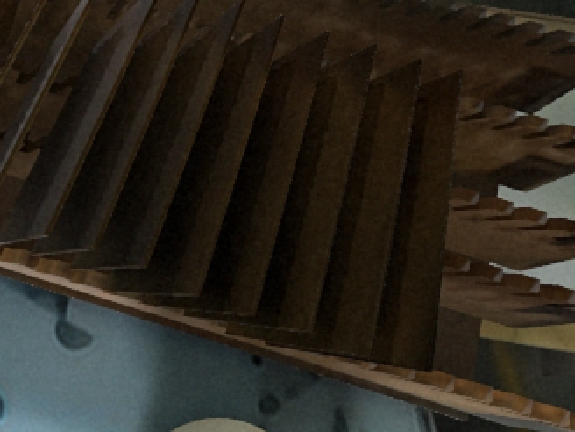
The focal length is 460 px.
Tell me which of the surface at 454,88 and the surface at 495,60 sits nearer to the lens.
Answer:
surface at 454,88
Is the surface at 223,136 in excess of 9 centimeters from the lens?
Answer:
Yes.
Compared with the surface at 516,125, is the surface at 121,246 closer to the camera?
Answer:
Yes.
Which is further off, the surface at 354,302 or the surface at 104,11?
Answer:
surface at 104,11
Estimate, in the real 3D scene, the distance from the surface at 516,125 to the surface at 104,11. (Unit: cm) Just the number.
Answer:
18
